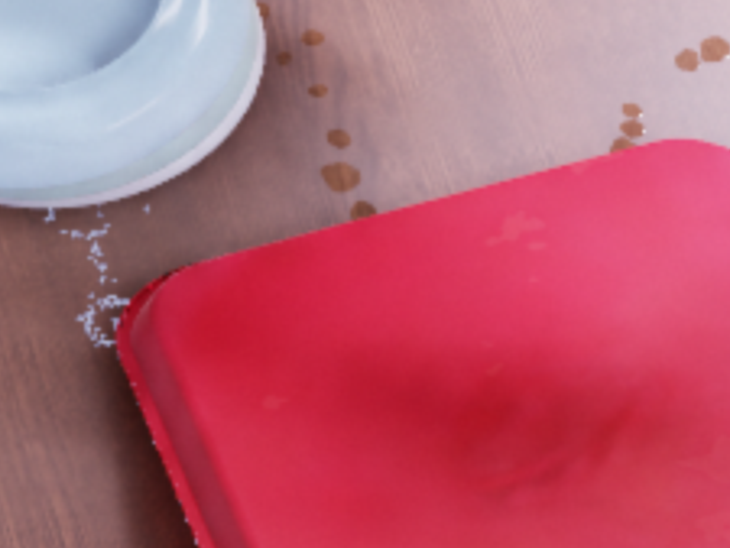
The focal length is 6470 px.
I'd like the distance from the camera to the spot at (403, 348).
(A) 2.72 m
(B) 4.72 m
Answer:
A
How far is the spot at (339, 85) away from the spot at (582, 413)?
(A) 0.49 m
(B) 0.26 m
(C) 0.14 m
(D) 0.07 m
Answer:
B
How far apart, point to point, are the spot at (37, 108) and the spot at (219, 228)?
(A) 0.43 m
(B) 0.20 m
(C) 0.10 m
Answer:
C
How far is the spot at (390, 355) from me, looking through this camera?
(A) 2.72 m
(B) 1.27 m
Answer:
A
Give an estimate of the distance between the spot at (4, 316) and the spot at (403, 348).
(A) 0.11 m
(B) 0.04 m
(C) 0.19 m
(D) 0.06 m
Answer:
C
At what distance from the camera does the spot at (582, 413) appear?
(A) 2.68 m
(B) 4.74 m
Answer:
A
Please verify whether the lens is less than 4 m from the spot at (4, 316).
(A) Yes
(B) No
Answer:
A
Find the distance between the spot at (37, 108) and the camera.
(A) 2.82 m
(B) 1.39 m
(C) 5.69 m
(D) 11.50 m
Answer:
A
